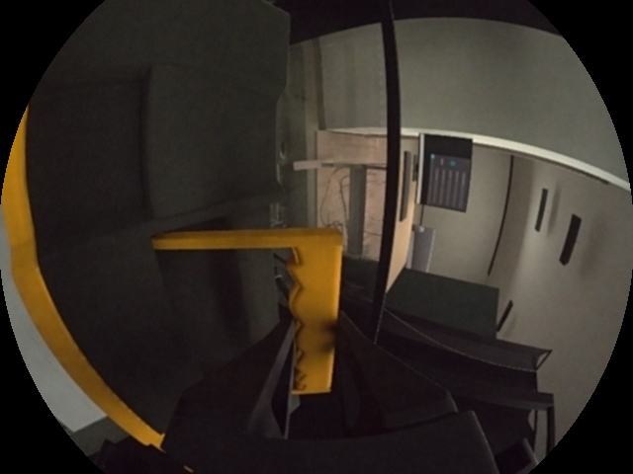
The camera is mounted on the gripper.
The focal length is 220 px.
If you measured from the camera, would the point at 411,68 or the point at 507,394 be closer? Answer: point at 507,394
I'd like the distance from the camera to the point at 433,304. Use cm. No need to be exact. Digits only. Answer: 164
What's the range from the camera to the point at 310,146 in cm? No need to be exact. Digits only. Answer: 158
